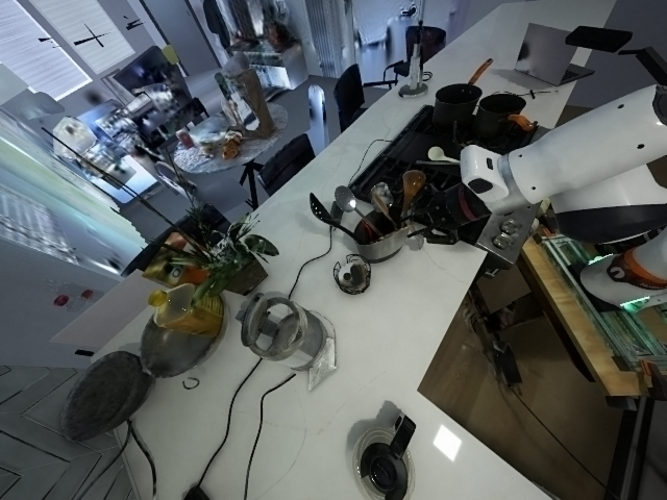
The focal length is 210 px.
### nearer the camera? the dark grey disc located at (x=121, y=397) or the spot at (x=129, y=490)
the spot at (x=129, y=490)

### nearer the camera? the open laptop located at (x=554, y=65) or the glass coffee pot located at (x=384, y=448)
the glass coffee pot

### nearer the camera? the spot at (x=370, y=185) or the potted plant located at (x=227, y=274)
the potted plant located at (x=227, y=274)

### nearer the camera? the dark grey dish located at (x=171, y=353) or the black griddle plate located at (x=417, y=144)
the dark grey dish

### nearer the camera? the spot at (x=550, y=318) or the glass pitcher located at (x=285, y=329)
the glass pitcher located at (x=285, y=329)

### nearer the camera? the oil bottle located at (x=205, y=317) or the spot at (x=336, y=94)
the oil bottle located at (x=205, y=317)

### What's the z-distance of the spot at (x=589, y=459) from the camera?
101 cm

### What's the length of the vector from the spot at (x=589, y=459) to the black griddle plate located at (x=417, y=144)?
175 cm

